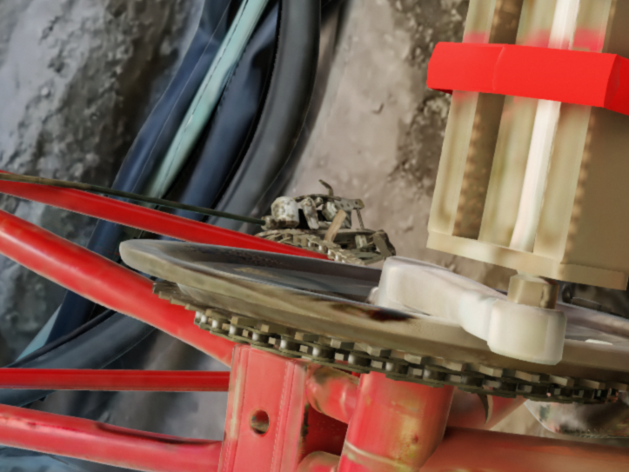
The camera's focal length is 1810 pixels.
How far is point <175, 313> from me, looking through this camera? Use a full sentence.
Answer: Looking through the camera, point <175, 313> is about 75.2 cm away.
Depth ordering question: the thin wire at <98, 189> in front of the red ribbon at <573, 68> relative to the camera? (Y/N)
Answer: N
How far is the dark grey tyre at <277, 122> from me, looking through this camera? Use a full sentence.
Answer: From the viewpoint of this photo, the dark grey tyre at <277, 122> is 158.1 cm away.
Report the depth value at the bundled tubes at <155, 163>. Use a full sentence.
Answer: The bundled tubes at <155, 163> sits 164.2 cm from the camera.
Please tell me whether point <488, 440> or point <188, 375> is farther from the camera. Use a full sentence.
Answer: When point <488, 440> and point <188, 375> are compared by camera distance, the farther is point <188, 375>.
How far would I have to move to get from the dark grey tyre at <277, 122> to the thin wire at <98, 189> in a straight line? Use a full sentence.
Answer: The distance separating the dark grey tyre at <277, 122> and the thin wire at <98, 189> is roughly 56.7 cm.
